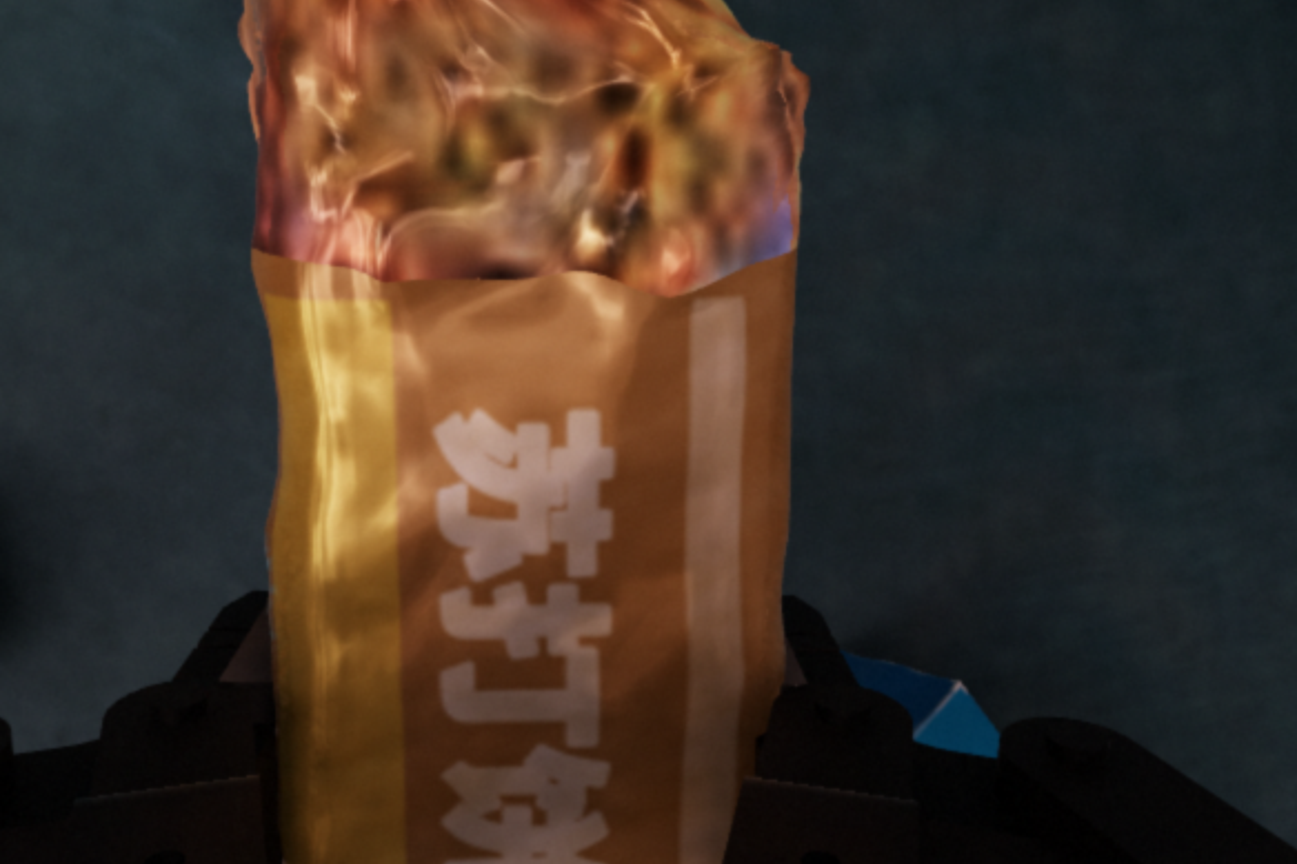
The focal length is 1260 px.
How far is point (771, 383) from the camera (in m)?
0.108
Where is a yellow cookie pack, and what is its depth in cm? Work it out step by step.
Pixel: (503, 101)
Edges: (273, 353), (794, 318)
Size in the image = sqrt((794 - 273)^2 + (353 - 318)^2) = 522 px
Real size: about 4.4 cm
Distance from the camera = focal length * real size / size in the image = 1260 * 4.4 / 522 = 10.6 cm
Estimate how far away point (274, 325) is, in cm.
10.6
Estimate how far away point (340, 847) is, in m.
0.112
